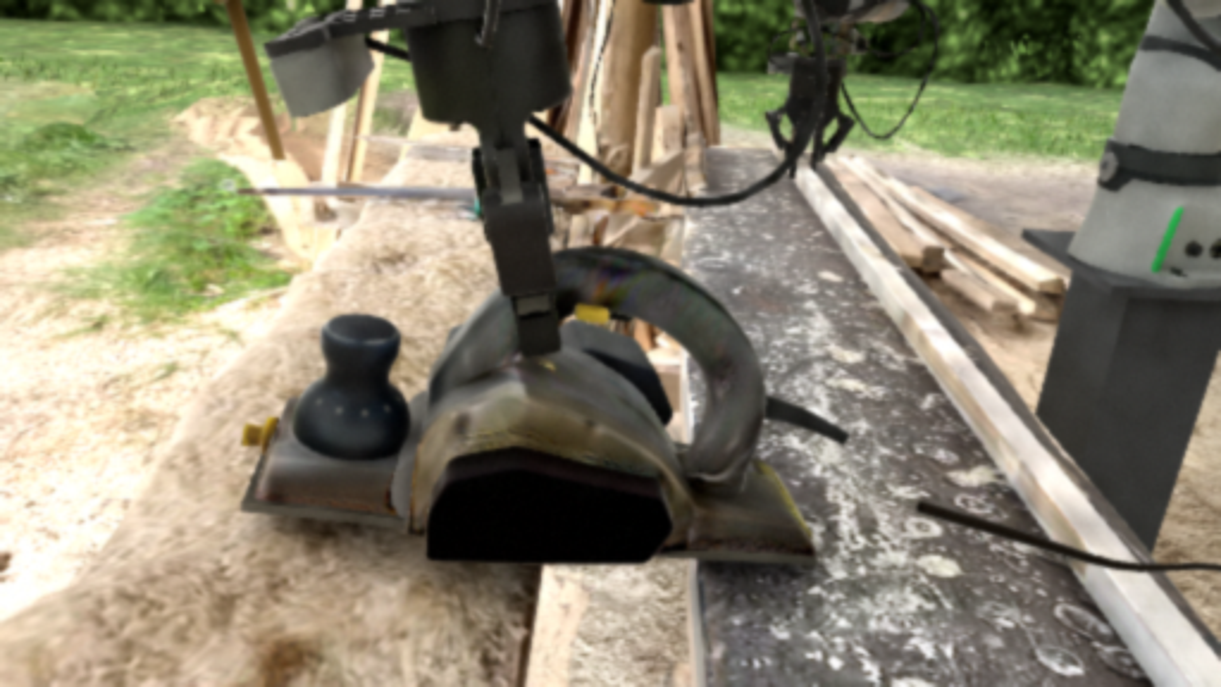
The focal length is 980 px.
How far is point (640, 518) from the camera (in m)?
0.497
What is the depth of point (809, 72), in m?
1.438
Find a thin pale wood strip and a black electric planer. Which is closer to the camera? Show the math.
Thin pale wood strip: pixel (926, 339), depth ≈ 87.1 cm
Black electric planer: pixel (425, 463), depth ≈ 49.6 cm
Depths: 49.6 < 87.1
Closer to the camera: black electric planer
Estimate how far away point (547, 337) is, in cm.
51.4
